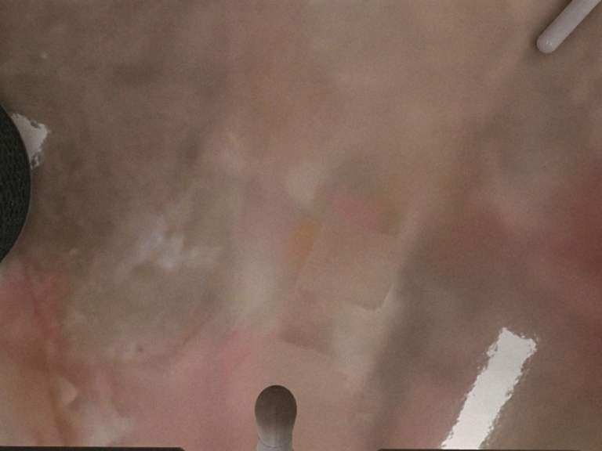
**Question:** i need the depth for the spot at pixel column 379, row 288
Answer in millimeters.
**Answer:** 205

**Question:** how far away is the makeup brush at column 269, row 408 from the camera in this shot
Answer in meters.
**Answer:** 0.120

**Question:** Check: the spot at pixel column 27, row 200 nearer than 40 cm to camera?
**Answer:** yes

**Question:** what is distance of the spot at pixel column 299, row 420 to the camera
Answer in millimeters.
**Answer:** 210

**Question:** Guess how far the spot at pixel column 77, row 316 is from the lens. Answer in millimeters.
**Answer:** 203

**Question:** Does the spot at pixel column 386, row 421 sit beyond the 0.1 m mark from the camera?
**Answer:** yes

